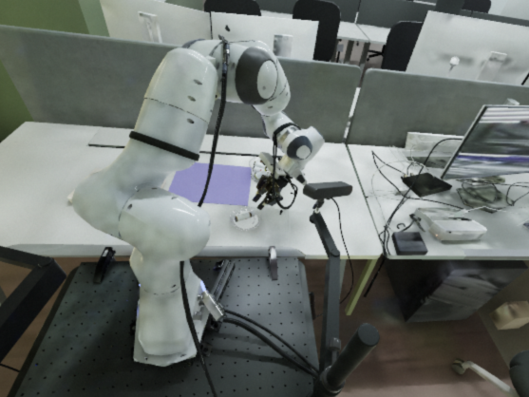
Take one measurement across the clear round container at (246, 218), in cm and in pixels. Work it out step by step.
Actual size ~ 12.4 cm
Edges: (230, 218), (262, 218)
Size in pixels = 262 - 230 = 32 px
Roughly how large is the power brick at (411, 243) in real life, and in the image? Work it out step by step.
Actual size ~ 12.2 cm
Edges: (393, 243), (424, 243)
Size in pixels = 424 - 393 = 31 px
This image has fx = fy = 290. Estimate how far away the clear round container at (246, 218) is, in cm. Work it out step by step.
Depth = focal length * actual size / size in pixels = 290 * 12.4 / 32 = 112.4 cm
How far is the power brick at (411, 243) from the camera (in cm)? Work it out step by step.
Depth = focal length * actual size / size in pixels = 290 * 12.2 / 31 = 114.1 cm
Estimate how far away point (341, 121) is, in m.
1.559
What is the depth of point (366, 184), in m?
1.386
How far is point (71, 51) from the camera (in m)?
1.217
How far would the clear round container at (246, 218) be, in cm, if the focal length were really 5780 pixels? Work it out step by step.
Depth = focal length * actual size / size in pixels = 5780 * 12.4 / 32 = 2239.8 cm
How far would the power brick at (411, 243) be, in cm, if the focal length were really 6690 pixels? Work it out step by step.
Depth = focal length * actual size / size in pixels = 6690 * 12.2 / 31 = 2632.8 cm
